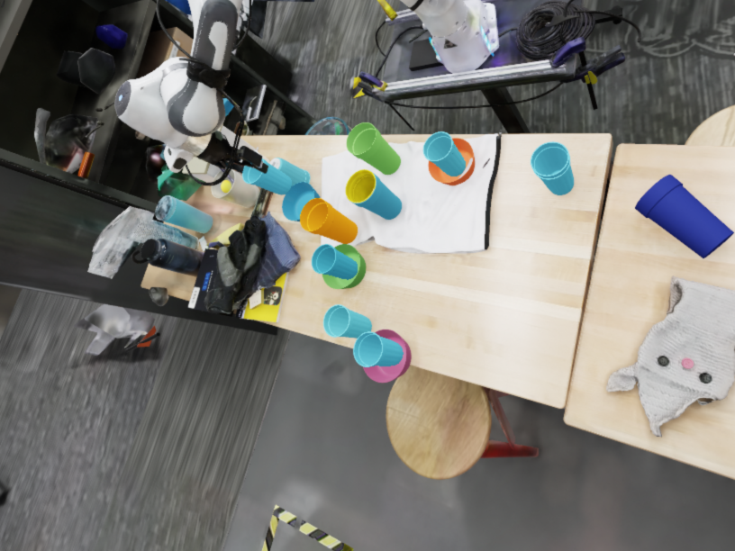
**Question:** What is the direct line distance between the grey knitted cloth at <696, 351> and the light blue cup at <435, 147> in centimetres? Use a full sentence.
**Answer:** The Euclidean distance from the grey knitted cloth at <696, 351> to the light blue cup at <435, 147> measures 68 centimeters.

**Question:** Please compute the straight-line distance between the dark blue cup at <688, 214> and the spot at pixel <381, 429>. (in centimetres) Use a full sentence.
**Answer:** From the dark blue cup at <688, 214> to the spot at pixel <381, 429> it is 174 centimeters.

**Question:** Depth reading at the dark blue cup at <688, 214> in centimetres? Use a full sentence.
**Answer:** From the lens, the dark blue cup at <688, 214> is about 78 centimeters away.

